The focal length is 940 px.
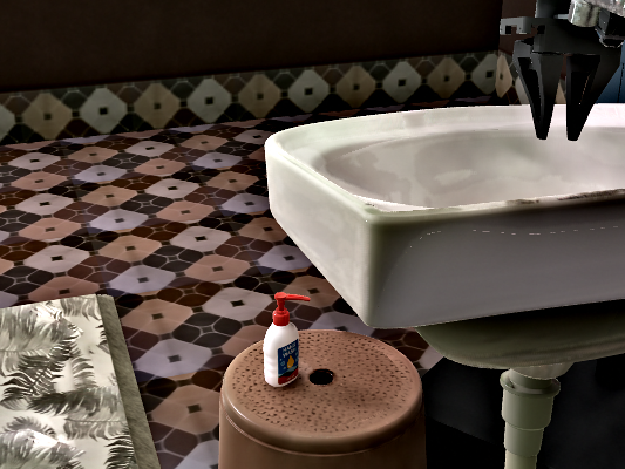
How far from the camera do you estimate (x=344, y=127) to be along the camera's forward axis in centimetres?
84.0

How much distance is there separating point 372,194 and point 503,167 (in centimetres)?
16.7

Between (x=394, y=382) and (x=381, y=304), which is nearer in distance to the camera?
(x=381, y=304)

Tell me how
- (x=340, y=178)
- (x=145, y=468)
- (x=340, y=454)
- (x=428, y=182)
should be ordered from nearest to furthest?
(x=340, y=178) → (x=428, y=182) → (x=340, y=454) → (x=145, y=468)

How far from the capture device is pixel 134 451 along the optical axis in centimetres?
171.7

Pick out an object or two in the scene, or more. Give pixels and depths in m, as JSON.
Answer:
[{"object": "white soap bottle", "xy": [279, 339], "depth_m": 1.310}]

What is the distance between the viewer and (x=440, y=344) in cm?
66.8

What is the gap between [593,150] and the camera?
89.2 cm

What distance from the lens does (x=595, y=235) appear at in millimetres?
627

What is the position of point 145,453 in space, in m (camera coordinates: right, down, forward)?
(-0.309, 0.406, 1.742)

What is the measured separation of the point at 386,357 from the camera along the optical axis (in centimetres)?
141.7

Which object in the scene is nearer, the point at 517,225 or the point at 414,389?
the point at 517,225

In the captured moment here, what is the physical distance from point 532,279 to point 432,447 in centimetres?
89.6

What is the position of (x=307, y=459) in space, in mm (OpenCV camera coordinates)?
(-6, 297, 1244)

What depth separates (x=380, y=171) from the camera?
819mm

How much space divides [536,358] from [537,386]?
0.326 ft

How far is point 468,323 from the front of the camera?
0.66m

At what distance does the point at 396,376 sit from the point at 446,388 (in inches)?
7.18
